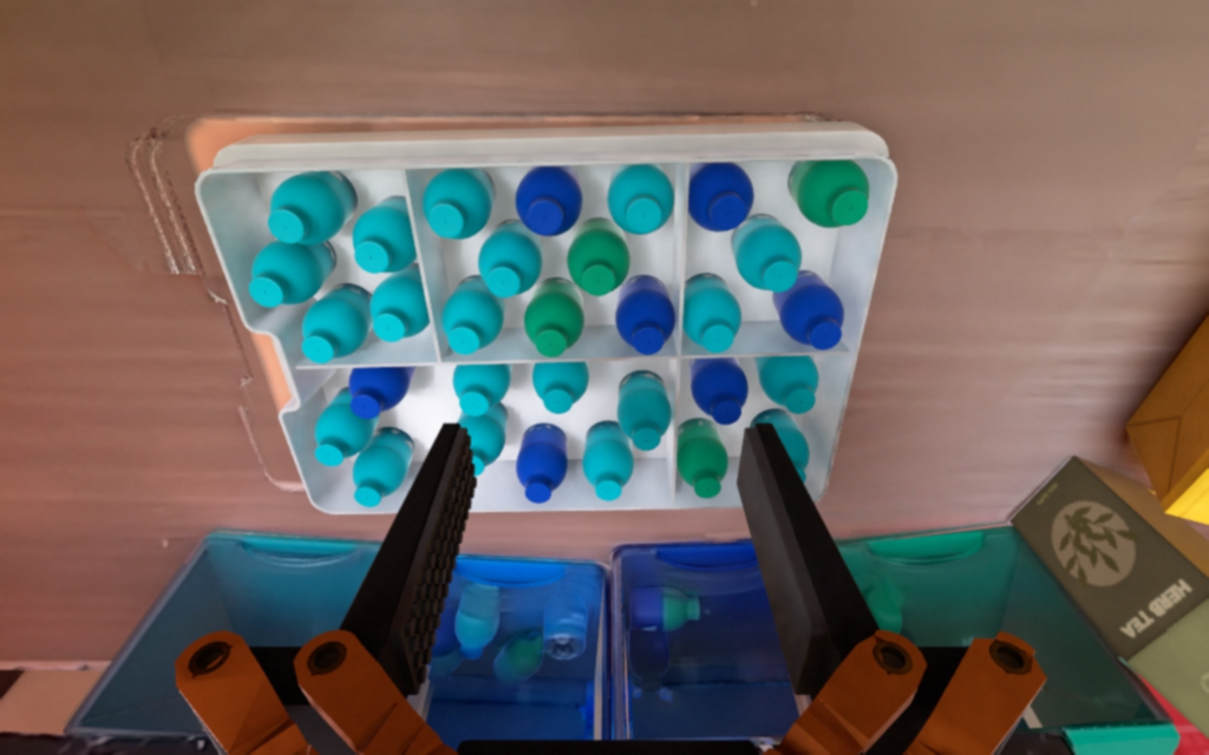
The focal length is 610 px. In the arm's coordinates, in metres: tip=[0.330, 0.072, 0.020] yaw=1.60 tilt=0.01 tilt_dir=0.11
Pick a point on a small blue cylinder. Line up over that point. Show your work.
Small blue cylinder: at (557, 202)
Where the gripper would land: (606, 278)
Offset right in the image ≈ -0.017 m
Offset up in the image ≈ 0.045 m
Image right, in the arm's axes = (cos(yaw), sin(yaw)) = (cos(1.60), sin(1.60)) = (-0.029, 1.000)
Image up, in the arm's axes = (-sin(yaw), cos(yaw)) = (-1.000, -0.029)
Move = offset right × image right + offset up × image up = -0.017 × (-0.029, 1.000) + 0.045 × (-1.000, -0.029) = (-0.045, -0.018) m
Target = tip + move = (0.330, 0.072) + (-0.045, -0.018) = (0.285, 0.054) m
Distance to move = √((-0.045)² + (-0.018)²) = 0.048 m
Lined up to begin with (within 0.02 m)? 0.048 ≥ 0.02, so no
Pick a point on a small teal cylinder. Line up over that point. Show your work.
Small teal cylinder: at (509, 263)
Where the gripper would land: (606, 278)
Offset right in the image ≈ -0.036 m
Offset up in the image ≈ 0.021 m
Image right, in the arm's axes = (cos(yaw), sin(yaw)) = (cos(1.60), sin(1.60)) = (-0.029, 1.000)
Image up, in the arm's axes = (-sin(yaw), cos(yaw)) = (-1.000, -0.029)
Move = offset right × image right + offset up × image up = -0.036 × (-0.029, 1.000) + 0.021 × (-1.000, -0.029) = (-0.020, -0.037) m
Target = tip + move = (0.330, 0.072) + (-0.020, -0.037) = (0.310, 0.035) m
Distance to move = √((-0.020)² + (-0.037)²) = 0.042 m
Lined up to begin with (within 0.02 m)? 0.042 ≥ 0.02, so no
